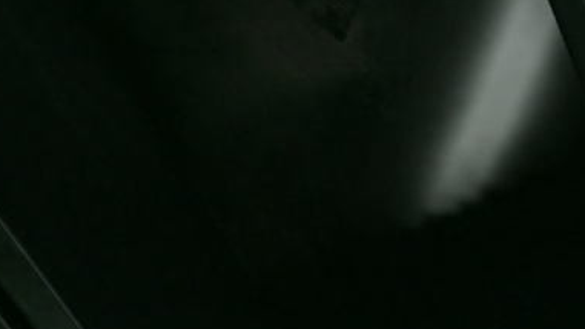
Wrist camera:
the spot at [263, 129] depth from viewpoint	24 centimeters.
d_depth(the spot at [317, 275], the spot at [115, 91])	3 centimeters.
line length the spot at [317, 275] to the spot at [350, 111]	5 centimeters.
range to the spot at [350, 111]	24 centimeters.
